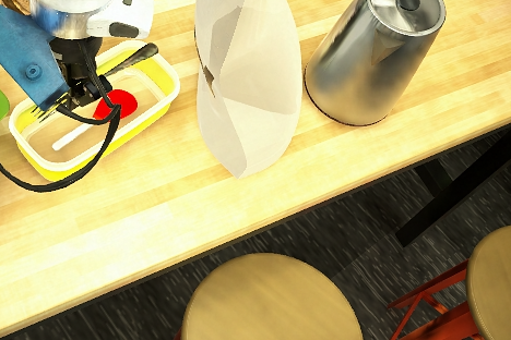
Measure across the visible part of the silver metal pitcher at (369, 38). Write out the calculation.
Actual size ≈ 13.6 cm
Edges: (339, 18), (417, 70)
Apparent size = √((417 - 339)² + (70 - 18)²) = 94 px
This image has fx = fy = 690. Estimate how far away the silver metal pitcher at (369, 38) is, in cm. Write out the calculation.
Depth = focal length × actual size / apparent size = 690 × 13.6 / 94 = 99.8 cm
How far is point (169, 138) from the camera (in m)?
1.022
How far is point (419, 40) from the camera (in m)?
0.931
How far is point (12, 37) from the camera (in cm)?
70.7
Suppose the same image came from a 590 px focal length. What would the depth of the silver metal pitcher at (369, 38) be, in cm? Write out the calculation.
Depth = focal length × actual size / apparent size = 590 × 13.6 / 94 = 85.4 cm
